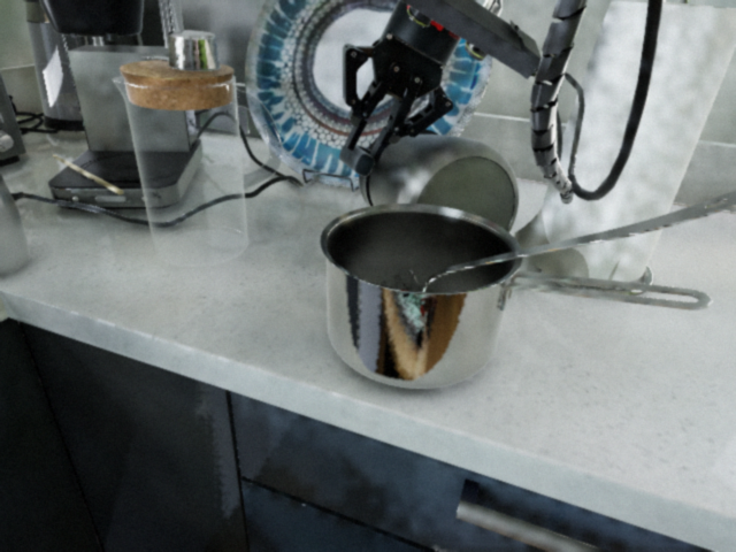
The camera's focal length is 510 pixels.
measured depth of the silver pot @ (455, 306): 381 millimetres
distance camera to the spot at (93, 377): 585 millimetres
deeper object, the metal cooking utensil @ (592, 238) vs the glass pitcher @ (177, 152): the glass pitcher
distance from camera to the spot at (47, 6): 627 millimetres
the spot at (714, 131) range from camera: 797 millimetres
